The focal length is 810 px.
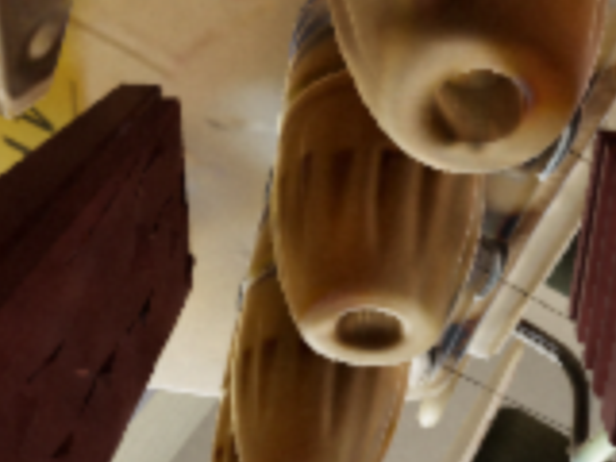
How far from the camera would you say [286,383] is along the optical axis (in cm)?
10.0

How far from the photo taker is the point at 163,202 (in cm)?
7.3

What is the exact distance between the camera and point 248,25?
0.112 meters

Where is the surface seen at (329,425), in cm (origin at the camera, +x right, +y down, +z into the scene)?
(0.3, 2.3, 9.7)

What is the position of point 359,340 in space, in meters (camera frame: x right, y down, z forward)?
(0.006, 0.011, 0.083)

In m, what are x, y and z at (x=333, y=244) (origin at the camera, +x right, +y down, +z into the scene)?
(0.003, 0.001, 0.077)

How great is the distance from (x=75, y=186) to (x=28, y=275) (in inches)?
0.47

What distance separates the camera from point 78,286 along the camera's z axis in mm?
55

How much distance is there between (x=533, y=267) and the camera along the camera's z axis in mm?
145

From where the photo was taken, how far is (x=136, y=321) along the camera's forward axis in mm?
67

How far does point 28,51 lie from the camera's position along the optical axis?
0.103 meters

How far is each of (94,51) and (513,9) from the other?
9.0 centimetres

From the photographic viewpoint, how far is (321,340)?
82mm

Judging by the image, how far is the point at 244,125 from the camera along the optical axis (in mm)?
126
